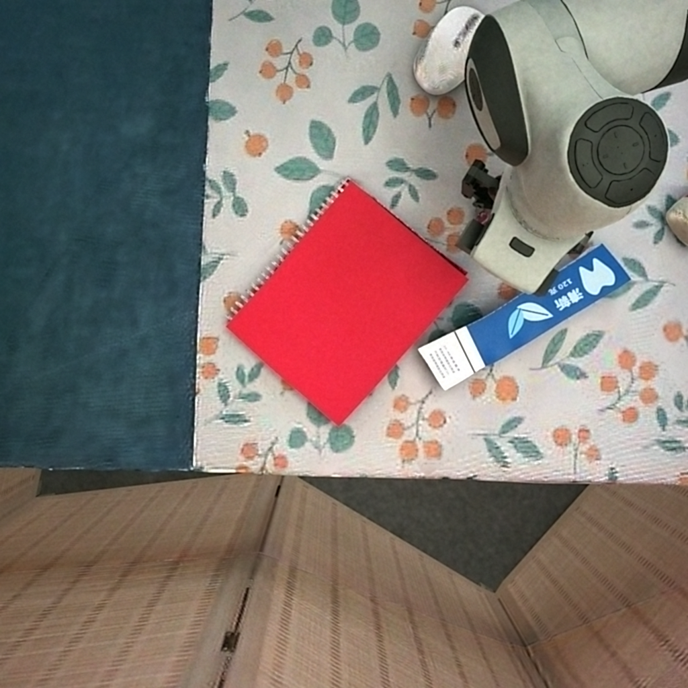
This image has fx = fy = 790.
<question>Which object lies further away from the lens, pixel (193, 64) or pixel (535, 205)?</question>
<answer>pixel (193, 64)</answer>
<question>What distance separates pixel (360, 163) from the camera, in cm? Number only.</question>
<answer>86.9</answer>
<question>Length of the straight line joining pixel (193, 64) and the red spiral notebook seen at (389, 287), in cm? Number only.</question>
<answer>32.4</answer>
